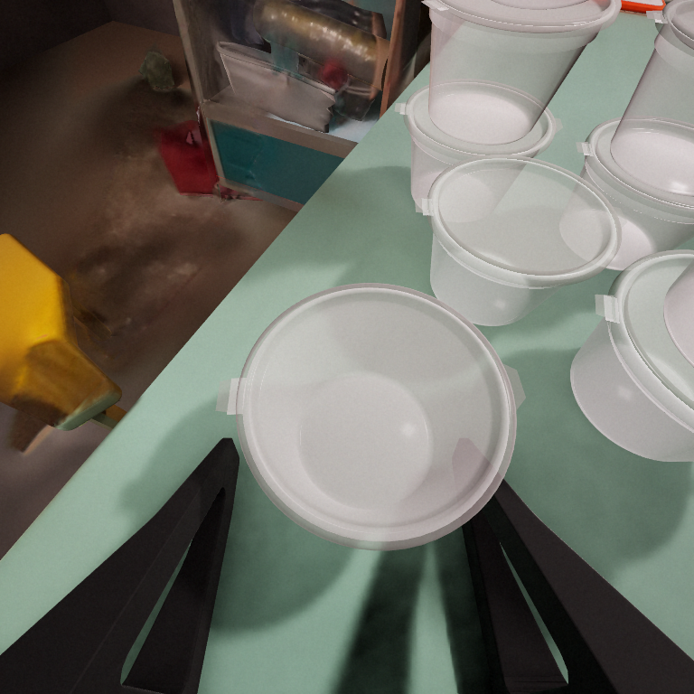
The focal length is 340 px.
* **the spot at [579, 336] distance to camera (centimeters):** 15.3
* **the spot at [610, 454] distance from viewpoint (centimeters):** 12.6
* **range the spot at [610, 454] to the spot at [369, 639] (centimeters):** 10.7
